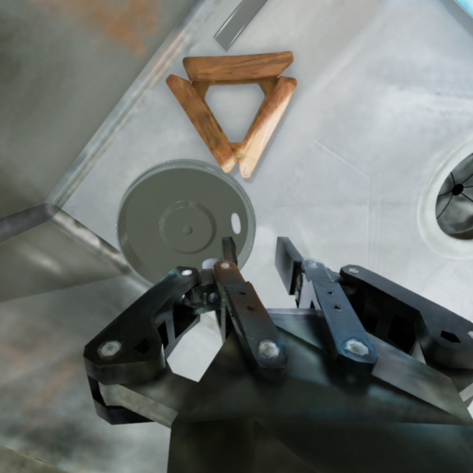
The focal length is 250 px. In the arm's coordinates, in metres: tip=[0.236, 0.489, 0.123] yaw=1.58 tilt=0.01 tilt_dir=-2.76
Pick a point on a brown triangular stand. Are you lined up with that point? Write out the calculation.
Brown triangular stand: at (249, 66)
Spot straight below the gripper: (244, 226)
Offset right in the picture ≈ -0.004 m
Offset up in the picture ≈ 0.116 m
Picture right, in the arm's axes = (cos(yaw), sin(yaw)) = (cos(1.58), sin(1.58)) = (-0.009, 1.000)
Picture up, in the arm's axes = (-sin(yaw), cos(yaw)) = (-1.000, -0.009)
Move = offset right · picture right + offset up · picture up = -0.004 · (-0.009, 1.000) + 0.116 · (-1.000, -0.009) = (-0.116, -0.005) m
New position = tip + move = (0.236, 0.489) + (-0.116, -0.005) = (0.120, 0.484) m
Distance to move = √((-0.116)² + (-0.005)²) = 0.116 m
Lined up (within 0.02 m)? 0.116 ≥ 0.02, so no
